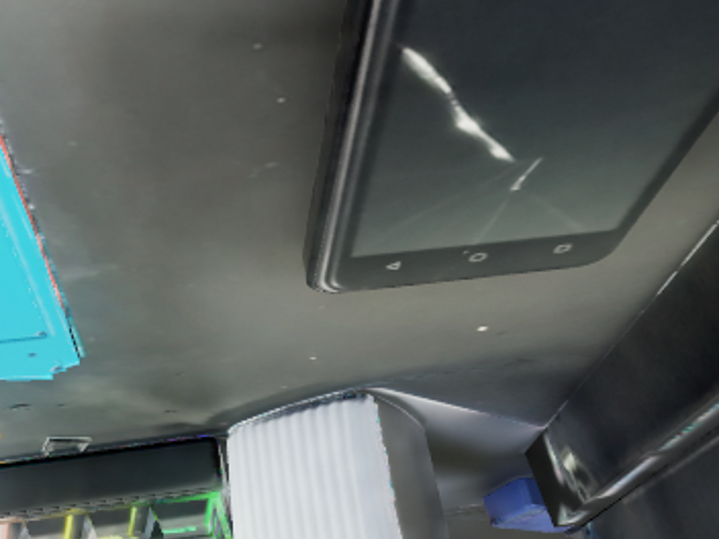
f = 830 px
depth of the spot at (x=662, y=348)	28.3cm
the black phone at (x=570, y=31) z distance from camera	14.7cm
the spot at (x=489, y=180) vs the spot at (x=446, y=407) nearer	the spot at (x=489, y=180)
distance from the black phone at (x=570, y=31) to the spot at (x=344, y=448)	18.3cm
Euclidean the spot at (x=489, y=180)–the spot at (x=376, y=431)	13.8cm
viewer distance to the spot at (x=577, y=499)	36.7cm
